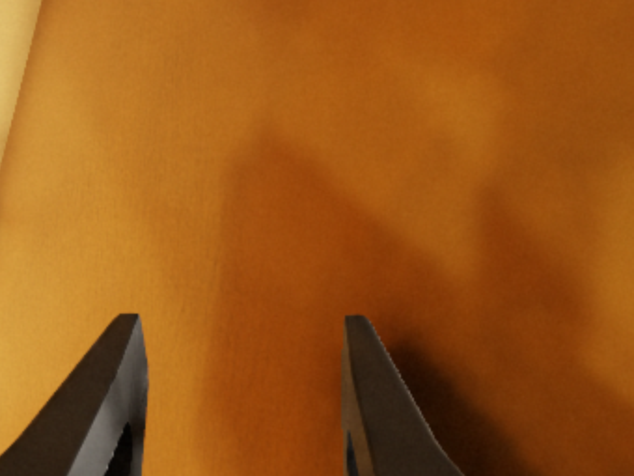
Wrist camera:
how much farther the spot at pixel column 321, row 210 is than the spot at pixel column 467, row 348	3.0 cm
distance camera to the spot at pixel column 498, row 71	11.2 cm
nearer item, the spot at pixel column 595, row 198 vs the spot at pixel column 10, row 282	the spot at pixel column 595, row 198
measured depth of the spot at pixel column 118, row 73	23.0 cm
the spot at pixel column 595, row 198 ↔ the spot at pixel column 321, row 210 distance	5.6 cm
